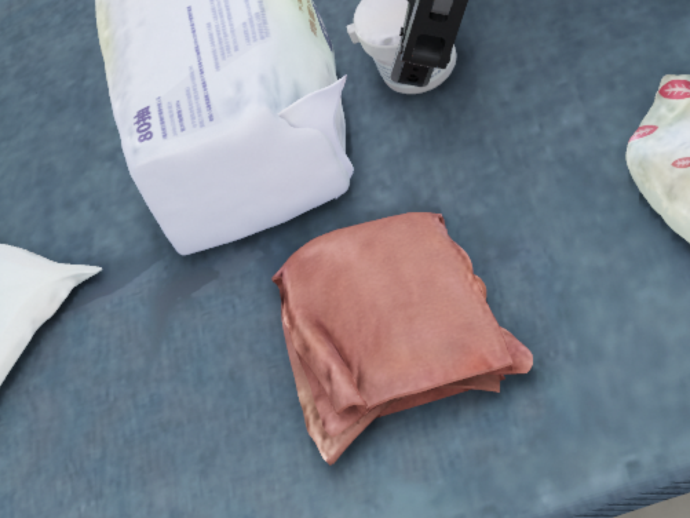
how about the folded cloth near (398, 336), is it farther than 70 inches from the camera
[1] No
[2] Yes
[1] No
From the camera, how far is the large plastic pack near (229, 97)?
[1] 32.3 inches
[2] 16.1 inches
[1] 32.3 inches
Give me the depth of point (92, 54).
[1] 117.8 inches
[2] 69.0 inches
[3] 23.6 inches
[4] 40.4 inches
[4] 40.4 inches
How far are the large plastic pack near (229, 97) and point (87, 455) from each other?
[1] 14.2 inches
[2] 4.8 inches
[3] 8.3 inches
[3] 8.3 inches
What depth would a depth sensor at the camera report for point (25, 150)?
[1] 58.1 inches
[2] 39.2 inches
[2] 39.2 inches
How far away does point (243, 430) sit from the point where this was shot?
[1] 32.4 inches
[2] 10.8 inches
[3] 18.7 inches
[1] 32.4 inches
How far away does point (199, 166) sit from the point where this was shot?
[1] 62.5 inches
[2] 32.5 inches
[2] 32.5 inches
